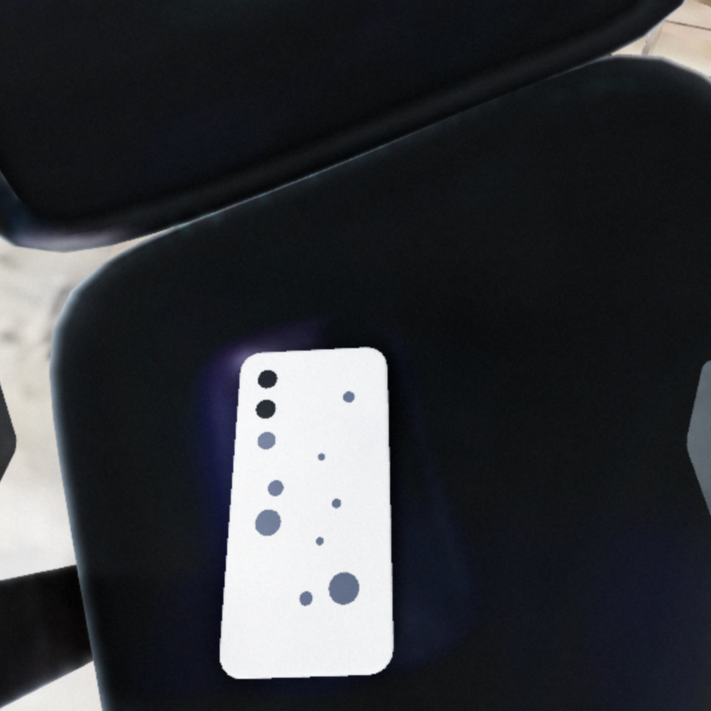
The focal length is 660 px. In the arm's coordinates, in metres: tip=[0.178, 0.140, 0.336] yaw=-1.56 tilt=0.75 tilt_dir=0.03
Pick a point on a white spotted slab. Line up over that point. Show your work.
White spotted slab: at (333, 559)
Spot straight below the gripper: (398, 518)
Error right in the image ≈ -0.031 m
Error up in the image ≈ -0.021 m
Image right, in the arm's axes = (cos(yaw), sin(yaw)) = (cos(-1.56), sin(-1.56)) = (0.011, -1.000)
Image up, in the arm's axes = (-sin(yaw), cos(yaw)) = (1.000, 0.011)
Move = error right · image right + error up · image up = -0.031 · (0.011, -1.000) + (-0.021) · (1.000, 0.011) = (-0.021, 0.031) m
New position = tip + move = (0.178, 0.140) + (-0.021, 0.031) = (0.157, 0.171) m
Length of the move = √((-0.021)² + 0.031²) = 0.037 m
Lined up before moving (within 0.02 m)? 0.037 ≥ 0.02, so no
